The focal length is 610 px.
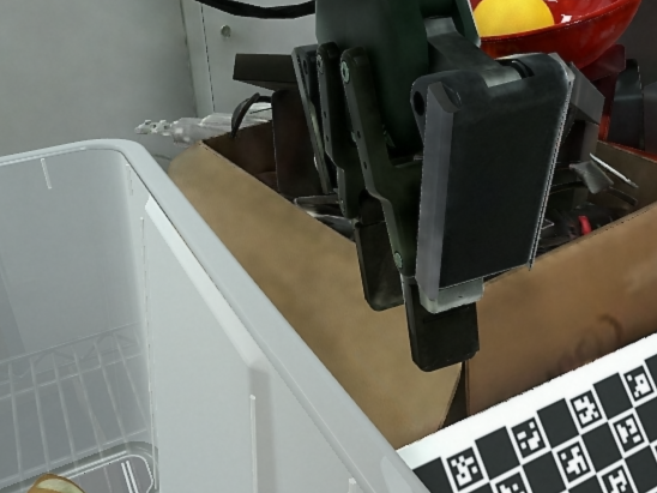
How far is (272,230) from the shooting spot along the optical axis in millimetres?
417

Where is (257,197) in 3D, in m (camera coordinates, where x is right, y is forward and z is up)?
(-0.052, 0.439, 0.036)

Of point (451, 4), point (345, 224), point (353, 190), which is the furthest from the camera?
point (345, 224)

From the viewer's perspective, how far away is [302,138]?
1.623ft

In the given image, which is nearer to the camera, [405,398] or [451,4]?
[451,4]

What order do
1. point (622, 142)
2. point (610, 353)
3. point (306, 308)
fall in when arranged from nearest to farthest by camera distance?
point (610, 353), point (306, 308), point (622, 142)

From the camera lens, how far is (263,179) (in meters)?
0.57

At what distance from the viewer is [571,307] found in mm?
335

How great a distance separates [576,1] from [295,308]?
34.4cm

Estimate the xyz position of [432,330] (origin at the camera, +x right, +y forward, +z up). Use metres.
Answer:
(0.033, 0.198, -0.027)

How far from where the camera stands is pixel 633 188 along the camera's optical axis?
0.47 m

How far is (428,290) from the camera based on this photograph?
0.540 feet

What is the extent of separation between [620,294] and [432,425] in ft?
0.43

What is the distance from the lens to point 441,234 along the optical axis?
0.490 ft

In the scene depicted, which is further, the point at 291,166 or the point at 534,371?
the point at 291,166

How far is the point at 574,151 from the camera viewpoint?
462 mm

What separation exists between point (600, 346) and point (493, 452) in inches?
3.58

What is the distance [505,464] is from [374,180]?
0.643ft

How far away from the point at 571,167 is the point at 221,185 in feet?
0.83

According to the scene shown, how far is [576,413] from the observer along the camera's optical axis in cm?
32.9

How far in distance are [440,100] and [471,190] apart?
0.02 meters

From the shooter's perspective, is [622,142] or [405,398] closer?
[405,398]

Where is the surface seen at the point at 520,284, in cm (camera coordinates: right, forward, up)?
(9.8, 32.0, -1.9)
